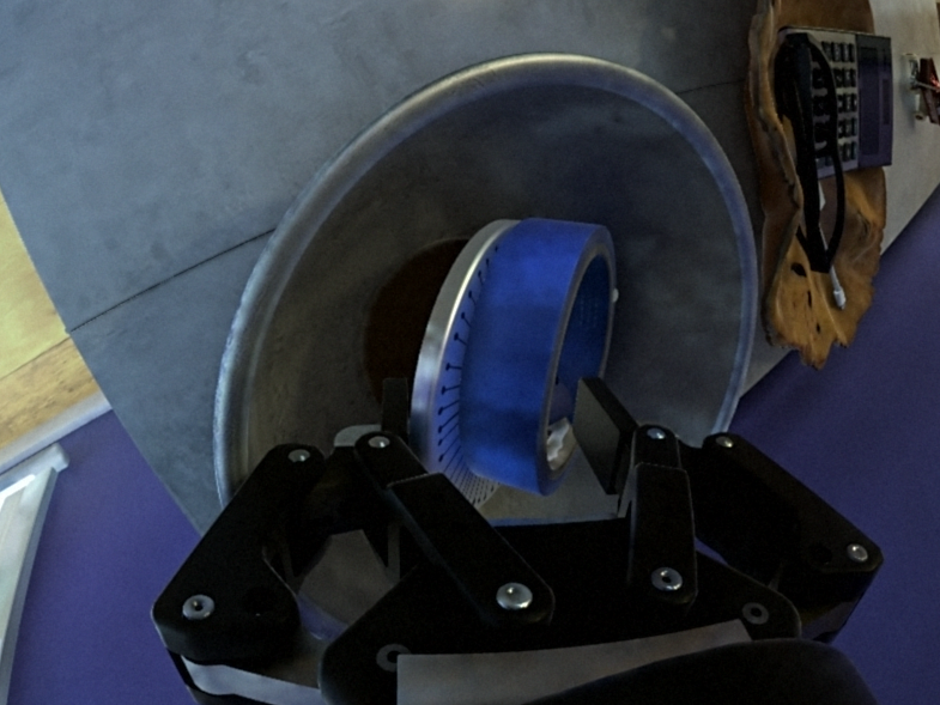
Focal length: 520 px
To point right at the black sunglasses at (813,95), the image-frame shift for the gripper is up.
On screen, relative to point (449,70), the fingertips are lower.
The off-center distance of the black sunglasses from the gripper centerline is 212 millimetres to the right.
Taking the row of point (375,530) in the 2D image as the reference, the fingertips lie above it.
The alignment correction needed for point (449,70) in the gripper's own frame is 13 millimetres to the left and 111 millimetres up.
